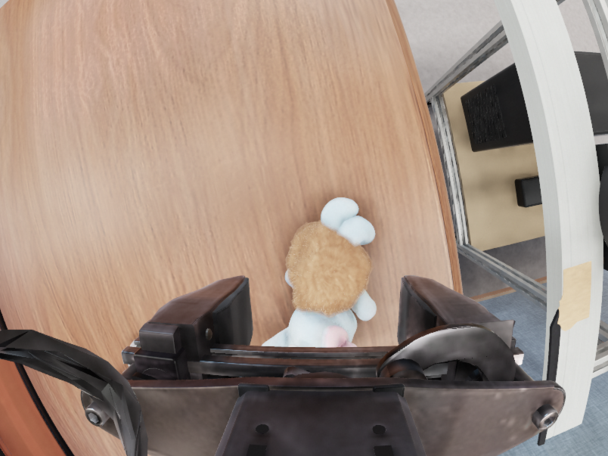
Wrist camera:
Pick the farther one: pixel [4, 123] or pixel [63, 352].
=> pixel [4, 123]
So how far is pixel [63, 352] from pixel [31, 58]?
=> about 0.303 m
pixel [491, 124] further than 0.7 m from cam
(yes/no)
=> no
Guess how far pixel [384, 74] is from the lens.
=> about 0.172 m
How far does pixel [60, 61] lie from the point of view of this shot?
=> about 0.189 m
